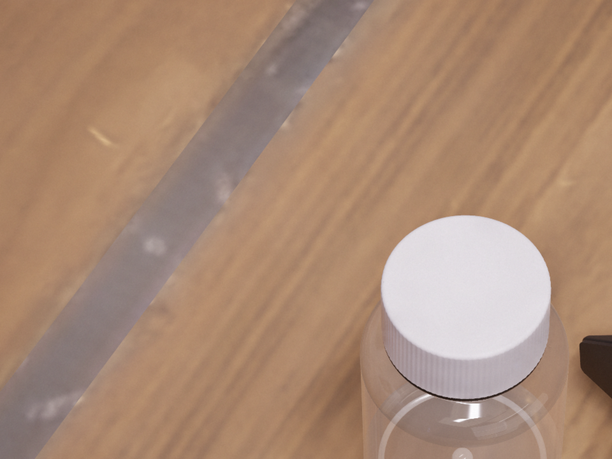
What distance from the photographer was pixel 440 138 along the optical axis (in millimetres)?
826

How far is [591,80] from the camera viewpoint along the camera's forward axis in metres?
0.834

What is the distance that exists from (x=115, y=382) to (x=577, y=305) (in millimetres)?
114

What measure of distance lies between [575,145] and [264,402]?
10.7cm

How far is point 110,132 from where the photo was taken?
2.721 ft

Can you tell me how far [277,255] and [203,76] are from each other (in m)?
0.058

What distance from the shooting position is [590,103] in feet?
2.723

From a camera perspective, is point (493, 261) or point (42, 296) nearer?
point (493, 261)

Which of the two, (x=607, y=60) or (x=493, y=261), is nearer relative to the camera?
(x=493, y=261)

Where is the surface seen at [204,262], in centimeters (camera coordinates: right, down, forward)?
(-2.5, 0.8, 80.7)

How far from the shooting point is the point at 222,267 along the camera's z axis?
0.807 meters

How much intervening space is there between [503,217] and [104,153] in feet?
0.334

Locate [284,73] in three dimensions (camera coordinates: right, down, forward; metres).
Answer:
(-0.006, -0.040, 0.838)

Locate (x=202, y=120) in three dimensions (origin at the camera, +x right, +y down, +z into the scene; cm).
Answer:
(-2.6, -2.8, 83.1)

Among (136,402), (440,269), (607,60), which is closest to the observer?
(440,269)

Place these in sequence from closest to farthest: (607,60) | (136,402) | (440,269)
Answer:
(440,269) → (136,402) → (607,60)

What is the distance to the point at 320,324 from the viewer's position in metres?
0.797

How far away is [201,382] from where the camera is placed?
789 millimetres

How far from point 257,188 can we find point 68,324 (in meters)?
0.060

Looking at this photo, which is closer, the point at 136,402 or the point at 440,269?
the point at 440,269

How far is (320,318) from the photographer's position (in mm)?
798

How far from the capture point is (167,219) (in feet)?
2.673

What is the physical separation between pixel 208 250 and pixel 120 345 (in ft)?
0.112
